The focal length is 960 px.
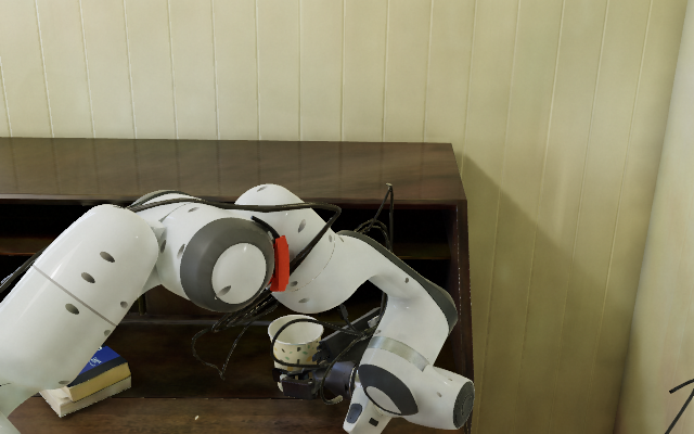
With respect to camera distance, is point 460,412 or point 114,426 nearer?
point 460,412

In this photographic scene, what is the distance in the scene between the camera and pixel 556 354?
217.6 centimetres

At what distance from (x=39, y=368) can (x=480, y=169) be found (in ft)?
3.903

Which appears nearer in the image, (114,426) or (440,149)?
(114,426)

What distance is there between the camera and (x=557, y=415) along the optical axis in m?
2.252

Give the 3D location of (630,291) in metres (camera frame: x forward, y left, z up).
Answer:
(2.105, -0.625, -0.164)

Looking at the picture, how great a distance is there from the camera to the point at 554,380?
7.246 ft

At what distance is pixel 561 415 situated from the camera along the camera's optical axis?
88.67 inches

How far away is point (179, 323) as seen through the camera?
1767 mm

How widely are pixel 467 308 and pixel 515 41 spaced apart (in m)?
0.563

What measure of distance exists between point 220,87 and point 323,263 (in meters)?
0.825

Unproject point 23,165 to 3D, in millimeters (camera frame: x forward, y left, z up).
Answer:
(1775, 601, 96)

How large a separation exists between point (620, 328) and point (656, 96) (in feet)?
1.794

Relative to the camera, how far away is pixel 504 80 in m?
1.888

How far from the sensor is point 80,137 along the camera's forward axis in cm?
192.9

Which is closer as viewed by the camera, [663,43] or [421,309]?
[421,309]

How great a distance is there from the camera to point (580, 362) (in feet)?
7.177
